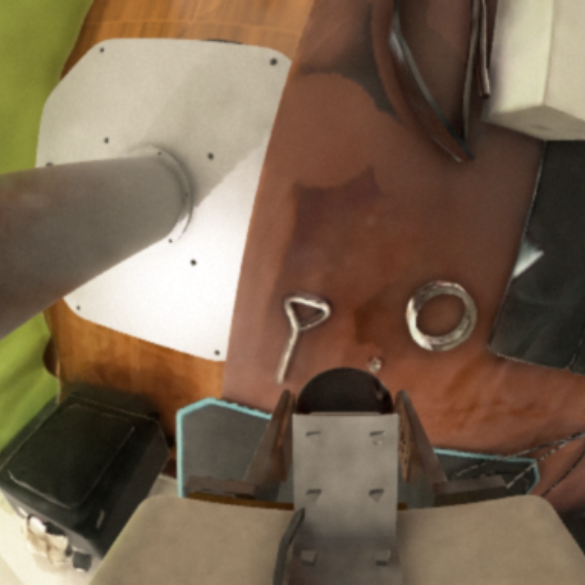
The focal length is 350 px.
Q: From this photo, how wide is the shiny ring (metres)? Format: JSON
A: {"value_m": 0.044}
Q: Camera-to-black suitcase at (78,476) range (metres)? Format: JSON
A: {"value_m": 0.728}
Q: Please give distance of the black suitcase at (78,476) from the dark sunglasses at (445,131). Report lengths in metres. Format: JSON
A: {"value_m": 1.171}
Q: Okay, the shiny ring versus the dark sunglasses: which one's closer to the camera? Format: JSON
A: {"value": "dark sunglasses"}
